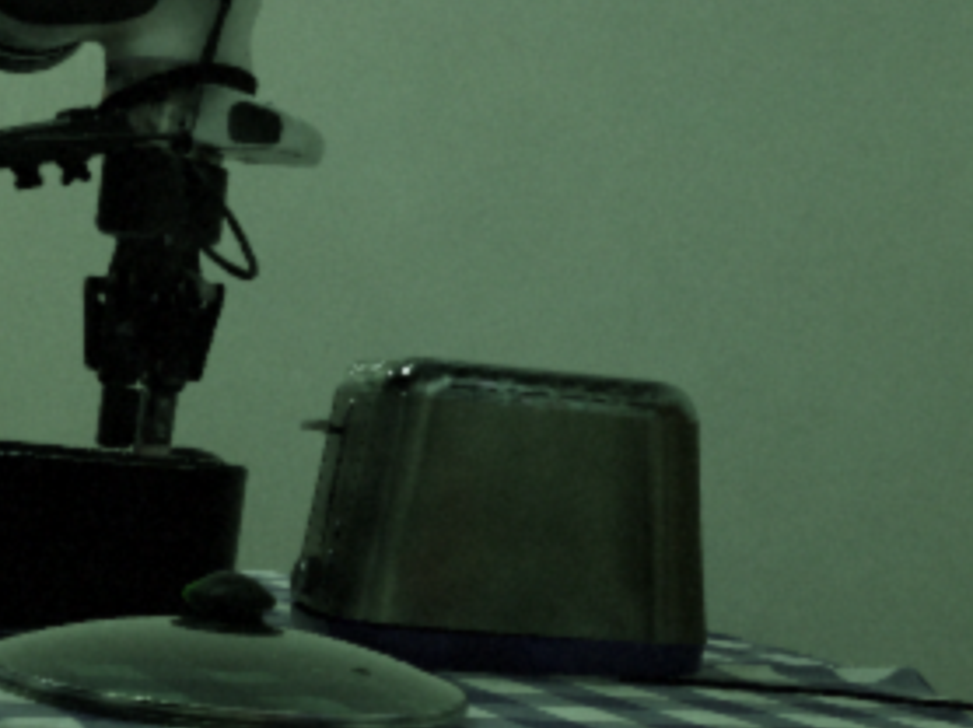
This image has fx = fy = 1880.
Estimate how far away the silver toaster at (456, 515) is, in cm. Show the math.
Actual span ≈ 23.9 cm
Edges: (312, 508), (699, 527)
Apparent span = √((699 − 312)² + (527 − 508)²) = 387 px
Depth = focal length × actual span / apparent span = 1880 × 23.9 / 387 = 116.1 cm
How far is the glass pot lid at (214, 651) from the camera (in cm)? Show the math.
Actual span ≈ 20.6 cm
Edges: (0, 637), (405, 664)
Apparent span = √((405 − 0)² + (664 − 637)²) = 406 px
Depth = focal length × actual span / apparent span = 1880 × 20.6 / 406 = 95.4 cm
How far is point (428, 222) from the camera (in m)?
1.828
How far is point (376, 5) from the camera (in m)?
1.886
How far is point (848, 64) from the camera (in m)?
1.599
